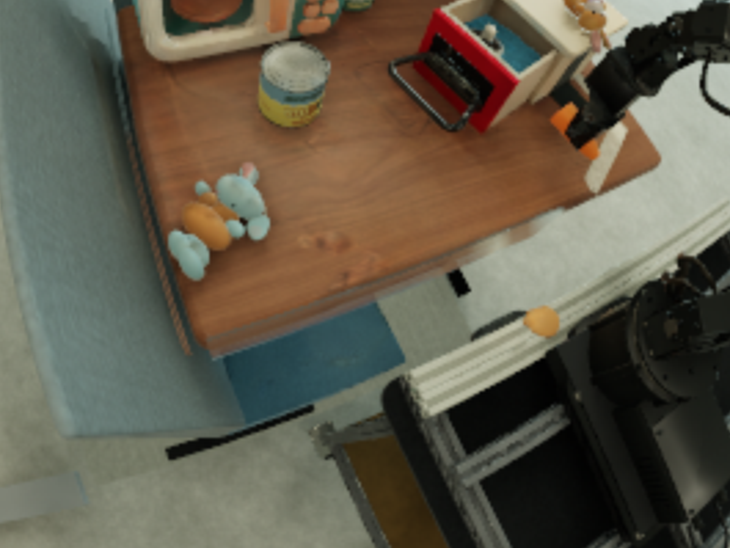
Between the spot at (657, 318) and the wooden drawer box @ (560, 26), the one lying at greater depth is the wooden drawer box @ (560, 26).
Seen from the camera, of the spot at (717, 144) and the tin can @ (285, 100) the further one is the spot at (717, 144).
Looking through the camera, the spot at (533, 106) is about 55.3 cm away.
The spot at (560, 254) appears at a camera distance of 128.6 cm.
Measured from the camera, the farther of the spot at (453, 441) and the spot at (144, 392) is the spot at (453, 441).
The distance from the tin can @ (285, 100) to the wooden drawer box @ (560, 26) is 30.7 cm.
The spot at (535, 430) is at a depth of 39.1 cm.
